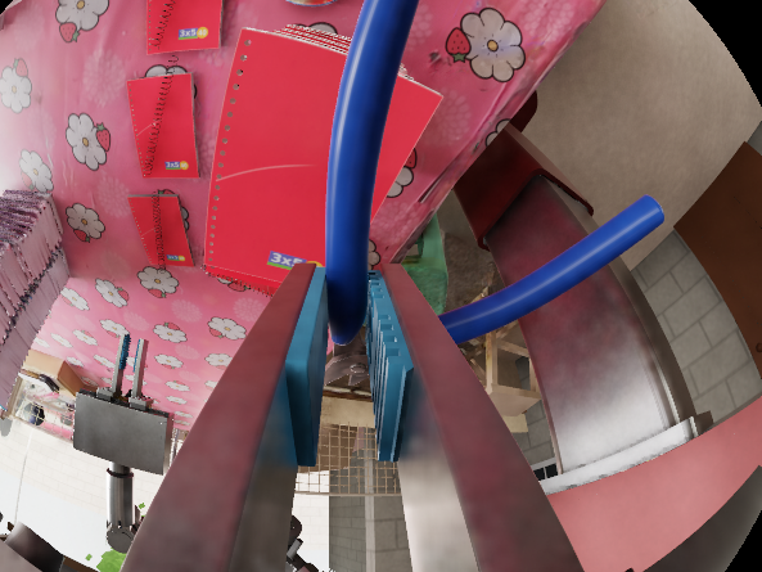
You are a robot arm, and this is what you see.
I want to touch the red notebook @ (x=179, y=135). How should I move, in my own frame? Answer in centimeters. 18.4 to the left, then 9.9 up, then 24.9 forward
